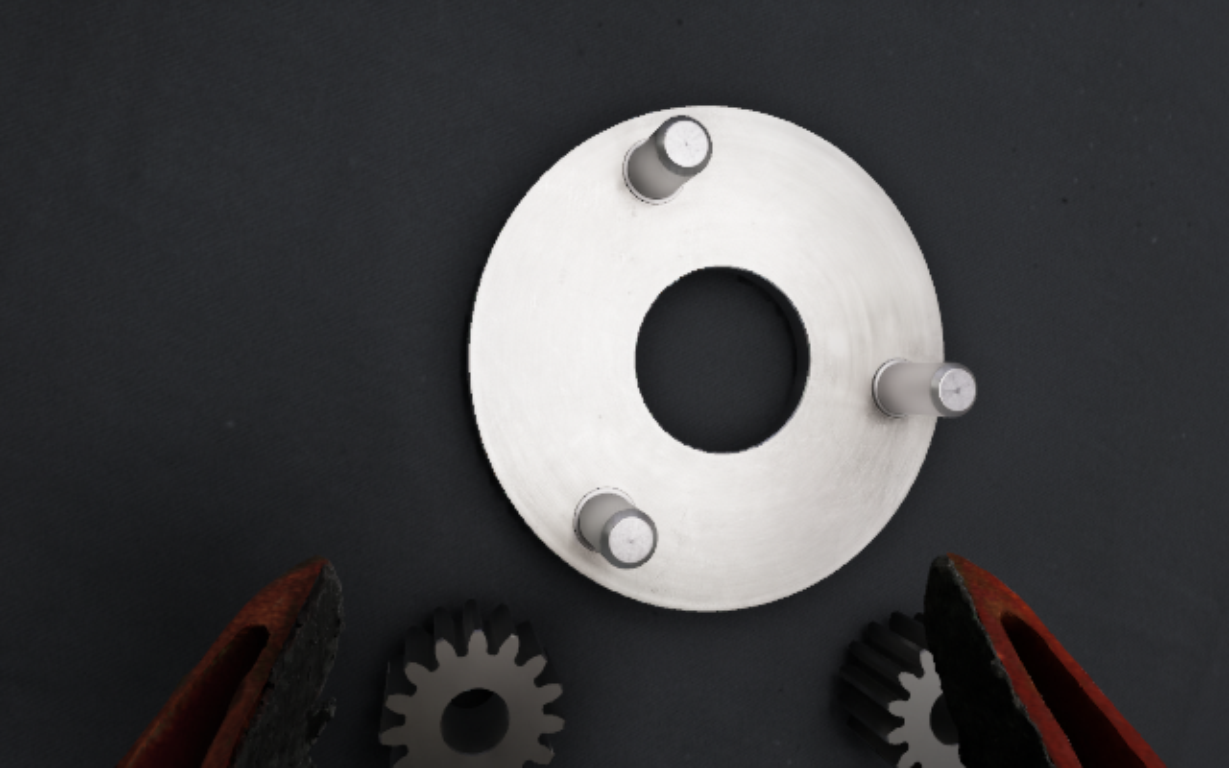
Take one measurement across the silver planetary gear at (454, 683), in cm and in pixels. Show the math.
Actual span ≈ 4.1 cm
Opposite edges: (386, 683), (562, 683)
Span in the image = 562 - 386 = 176 px
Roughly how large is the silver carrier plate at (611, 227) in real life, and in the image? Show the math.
Actual span ≈ 13.7 cm
Opposite edges: (532, 184), (879, 531)
Span in the image = sqrt((879 - 532)^2 + (531 - 184)^2) = 491 px
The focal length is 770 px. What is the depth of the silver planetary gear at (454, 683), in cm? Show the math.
Depth = focal length * actual span / span in the image = 770 * 4.1 / 176 = 17.9 cm
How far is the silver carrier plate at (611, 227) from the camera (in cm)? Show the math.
Depth = focal length * actual span / span in the image = 770 * 13.7 / 491 = 21.5 cm
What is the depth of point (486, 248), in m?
0.201
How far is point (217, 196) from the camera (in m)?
0.185
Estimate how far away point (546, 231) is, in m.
0.196
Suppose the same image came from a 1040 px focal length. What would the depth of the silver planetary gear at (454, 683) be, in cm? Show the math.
Depth = focal length * actual span / span in the image = 1040 * 4.1 / 176 = 24.2 cm
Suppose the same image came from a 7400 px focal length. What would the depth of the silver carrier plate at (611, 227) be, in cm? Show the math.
Depth = focal length * actual span / span in the image = 7400 * 13.7 / 491 = 206.5 cm
